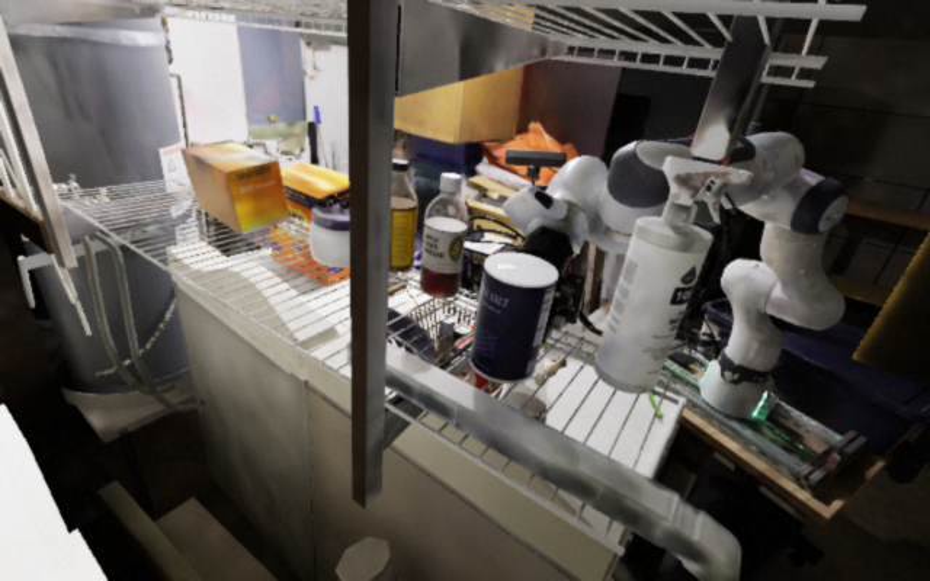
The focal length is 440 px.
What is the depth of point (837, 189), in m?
0.753
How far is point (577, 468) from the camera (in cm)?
38.9
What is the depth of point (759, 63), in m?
0.341
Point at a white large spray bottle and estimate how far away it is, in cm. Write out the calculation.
Location: (641, 297)
Edge pixels: (621, 390), (675, 226)
Apparent size = √((675 − 621)² + (390 − 226)²) = 173 px
Real size ≈ 20.7 cm
Distance from the camera = focal length × real size / apparent size = 440 × 20.7 / 173 = 52.6 cm
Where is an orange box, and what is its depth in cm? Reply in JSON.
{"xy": [228, 166], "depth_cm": 79.6}
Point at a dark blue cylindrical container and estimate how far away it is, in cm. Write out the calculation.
Location: (502, 349)
Edge pixels: (493, 381), (525, 254)
Apparent size = √((525 − 493)² + (381 − 254)²) = 131 px
Real size ≈ 15.8 cm
Distance from the camera = focal length × real size / apparent size = 440 × 15.8 / 131 = 53.1 cm
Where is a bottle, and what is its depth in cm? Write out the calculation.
Location: (445, 214)
Edge pixels: (439, 299), (448, 191)
Apparent size = √((448 − 439)² + (299 − 191)²) = 108 px
Real size ≈ 16.7 cm
Distance from the camera = focal length × real size / apparent size = 440 × 16.7 / 108 = 68.0 cm
